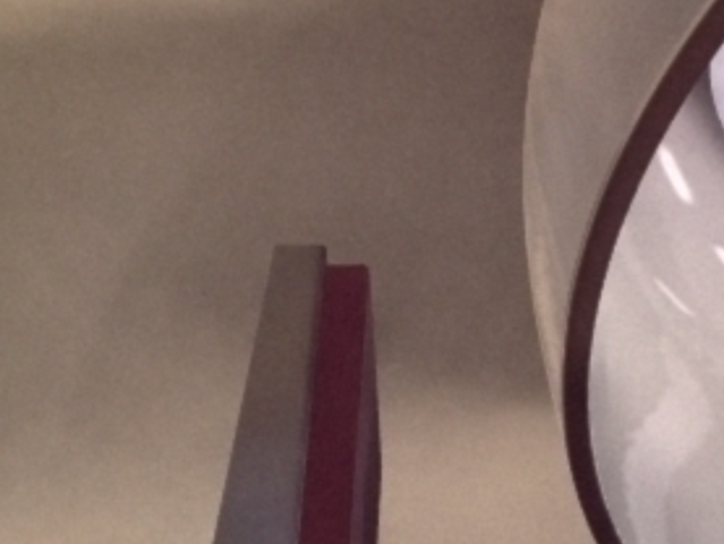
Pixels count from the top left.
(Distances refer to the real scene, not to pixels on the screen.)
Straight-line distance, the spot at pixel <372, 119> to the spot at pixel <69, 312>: 4.0 centimetres.
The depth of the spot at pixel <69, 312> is 22.1 centimetres.
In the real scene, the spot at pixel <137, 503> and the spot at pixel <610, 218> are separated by 12.4 centimetres, point to point.
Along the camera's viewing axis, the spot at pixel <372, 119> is 20.9 centimetres out.
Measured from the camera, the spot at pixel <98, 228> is 21.4 centimetres away.
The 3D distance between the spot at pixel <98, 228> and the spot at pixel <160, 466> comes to 3.8 centimetres.
